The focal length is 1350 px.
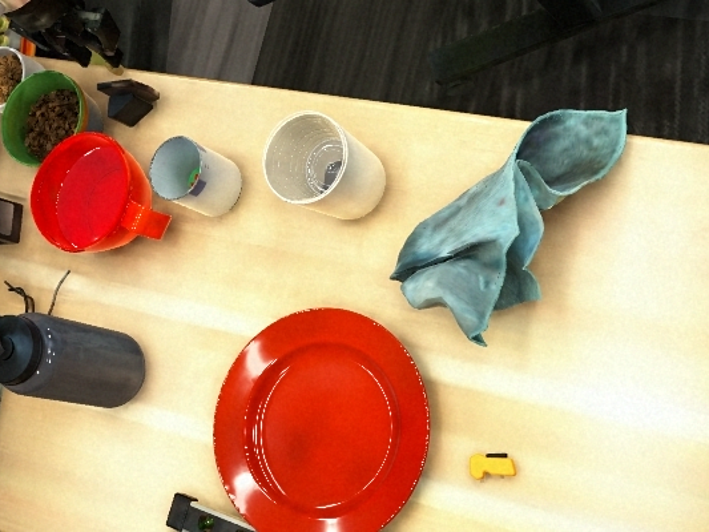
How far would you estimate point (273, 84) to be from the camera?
2.765 metres

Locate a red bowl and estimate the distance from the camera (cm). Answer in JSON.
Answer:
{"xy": [76, 192], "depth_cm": 161.5}

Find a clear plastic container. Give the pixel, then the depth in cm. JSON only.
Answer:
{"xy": [306, 141], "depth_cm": 144.5}

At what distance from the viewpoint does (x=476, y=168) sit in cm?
143.6

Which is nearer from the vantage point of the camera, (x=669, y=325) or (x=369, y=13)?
(x=669, y=325)

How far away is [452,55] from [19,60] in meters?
0.914

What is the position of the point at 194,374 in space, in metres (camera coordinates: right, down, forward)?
(-0.183, 0.124, 1.544)

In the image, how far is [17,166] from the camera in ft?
5.635

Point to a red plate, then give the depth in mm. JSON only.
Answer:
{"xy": [299, 415], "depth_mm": 1469}

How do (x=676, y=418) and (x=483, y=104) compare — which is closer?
(x=676, y=418)

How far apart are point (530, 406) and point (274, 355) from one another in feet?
0.967

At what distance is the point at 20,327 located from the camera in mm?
1412

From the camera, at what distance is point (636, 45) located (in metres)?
2.421

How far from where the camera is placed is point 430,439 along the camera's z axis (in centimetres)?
140.3

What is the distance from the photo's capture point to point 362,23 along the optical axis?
269.3 centimetres

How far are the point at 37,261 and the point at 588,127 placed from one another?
2.336ft

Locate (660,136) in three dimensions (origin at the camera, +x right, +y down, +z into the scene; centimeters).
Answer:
(53.8, -22.8, 237.0)

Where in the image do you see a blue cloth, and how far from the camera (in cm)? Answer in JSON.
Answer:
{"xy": [475, 233], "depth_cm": 133.0}

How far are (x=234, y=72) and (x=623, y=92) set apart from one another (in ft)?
2.750

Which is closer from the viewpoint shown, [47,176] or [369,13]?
[47,176]

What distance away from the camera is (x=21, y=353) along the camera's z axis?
4.609 feet
